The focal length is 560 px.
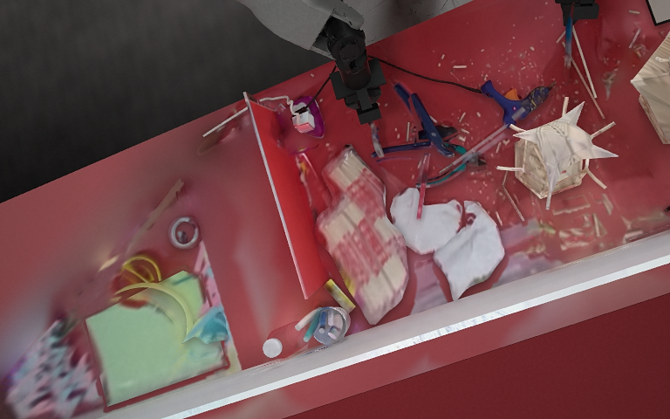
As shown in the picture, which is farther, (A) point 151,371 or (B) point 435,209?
(A) point 151,371

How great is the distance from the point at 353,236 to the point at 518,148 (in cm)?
39.2

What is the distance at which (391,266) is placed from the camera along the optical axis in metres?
1.20

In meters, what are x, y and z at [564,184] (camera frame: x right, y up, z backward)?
(0.471, 0.051, -1.156)

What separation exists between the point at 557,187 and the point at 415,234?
12.03 inches

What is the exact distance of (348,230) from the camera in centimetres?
121.3

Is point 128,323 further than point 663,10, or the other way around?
point 128,323

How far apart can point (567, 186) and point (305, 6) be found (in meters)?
0.64

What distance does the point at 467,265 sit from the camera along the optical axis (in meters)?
1.17

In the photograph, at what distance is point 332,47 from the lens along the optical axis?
38.60 inches

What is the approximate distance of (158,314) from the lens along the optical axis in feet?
4.31

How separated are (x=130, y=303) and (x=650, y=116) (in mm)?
1198

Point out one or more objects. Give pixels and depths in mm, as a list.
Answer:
- translucent pinkish strip (426, 167): 1210 mm
- light green paper sheet (127, 335): 1325 mm
- flat white tissue (434, 227): 1193 mm
- small beige stick tower (543, 146): 997 mm
- crumpled white tissue (475, 243): 1174 mm
- red board (270, 122): 1243 mm

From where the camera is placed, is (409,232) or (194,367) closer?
(409,232)

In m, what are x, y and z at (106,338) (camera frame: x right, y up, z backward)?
(-0.540, -0.305, -1.335)

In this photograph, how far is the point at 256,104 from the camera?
3.954 feet

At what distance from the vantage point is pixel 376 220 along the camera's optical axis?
3.958ft

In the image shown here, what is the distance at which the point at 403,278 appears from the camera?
1196mm
